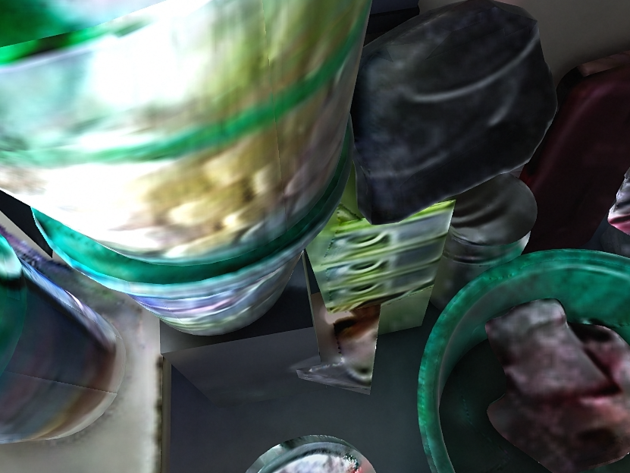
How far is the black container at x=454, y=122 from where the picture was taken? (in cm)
27.7 cm
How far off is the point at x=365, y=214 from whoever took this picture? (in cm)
30.9 cm
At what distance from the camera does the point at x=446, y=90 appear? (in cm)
27.2 cm
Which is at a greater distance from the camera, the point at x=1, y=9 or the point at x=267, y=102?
The point at x=267, y=102
